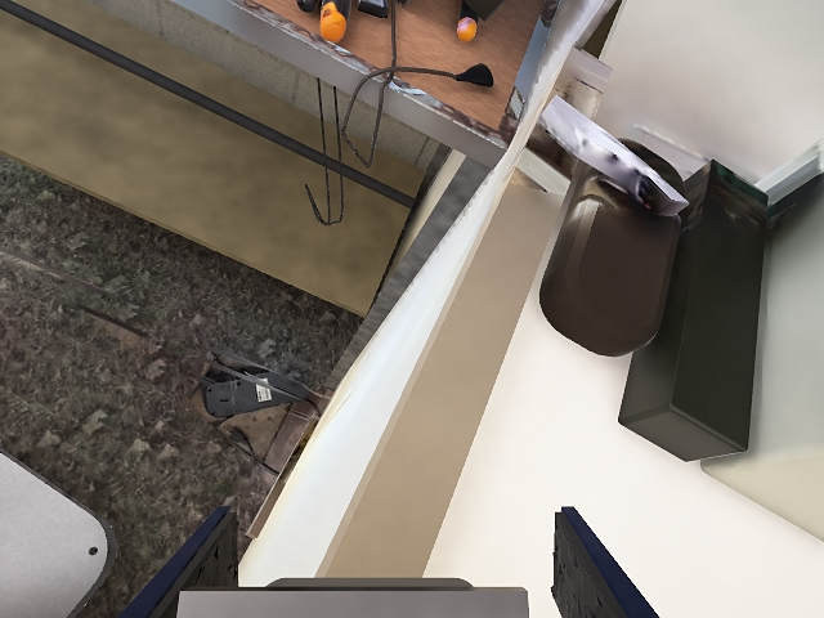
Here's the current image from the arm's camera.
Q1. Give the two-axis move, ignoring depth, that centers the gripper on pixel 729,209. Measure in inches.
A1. 11.1 in to the right, 5.1 in up

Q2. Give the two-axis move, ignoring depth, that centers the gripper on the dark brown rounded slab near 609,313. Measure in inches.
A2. 5.8 in to the right, 1.8 in up

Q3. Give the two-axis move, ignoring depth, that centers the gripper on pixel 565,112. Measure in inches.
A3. 5.1 in to the right, 8.0 in up

